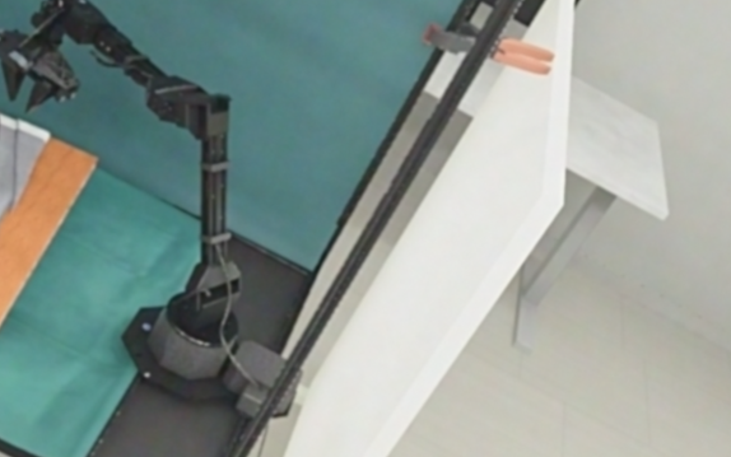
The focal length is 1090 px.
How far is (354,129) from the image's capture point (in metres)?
2.009

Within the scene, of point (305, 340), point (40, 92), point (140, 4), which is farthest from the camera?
point (140, 4)

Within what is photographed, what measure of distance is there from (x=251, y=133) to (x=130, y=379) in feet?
1.863

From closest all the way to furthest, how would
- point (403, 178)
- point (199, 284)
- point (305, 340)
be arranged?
1. point (403, 178)
2. point (305, 340)
3. point (199, 284)

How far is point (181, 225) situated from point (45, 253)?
1.015 feet

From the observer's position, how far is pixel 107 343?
5.789 feet

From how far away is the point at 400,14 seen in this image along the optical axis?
1.887 m

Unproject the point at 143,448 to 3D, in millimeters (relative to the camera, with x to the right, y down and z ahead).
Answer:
(-333, 331, 1629)

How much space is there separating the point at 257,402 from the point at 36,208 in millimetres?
493

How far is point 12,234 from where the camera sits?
67.89 inches

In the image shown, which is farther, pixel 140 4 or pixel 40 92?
pixel 140 4

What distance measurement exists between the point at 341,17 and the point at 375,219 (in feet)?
2.522

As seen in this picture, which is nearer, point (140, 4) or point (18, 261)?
point (18, 261)

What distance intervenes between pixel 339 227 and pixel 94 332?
55.2 centimetres

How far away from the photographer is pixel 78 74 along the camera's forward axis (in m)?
2.058

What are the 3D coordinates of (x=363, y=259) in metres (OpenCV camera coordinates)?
(-0.002, 0.036, 1.259)

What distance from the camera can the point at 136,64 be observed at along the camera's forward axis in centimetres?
170.1

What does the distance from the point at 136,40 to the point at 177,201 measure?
32.3cm

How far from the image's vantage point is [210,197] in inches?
65.52

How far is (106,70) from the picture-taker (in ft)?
6.709

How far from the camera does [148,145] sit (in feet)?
6.885

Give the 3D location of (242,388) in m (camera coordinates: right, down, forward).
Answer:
(-0.199, 0.260, 1.760)
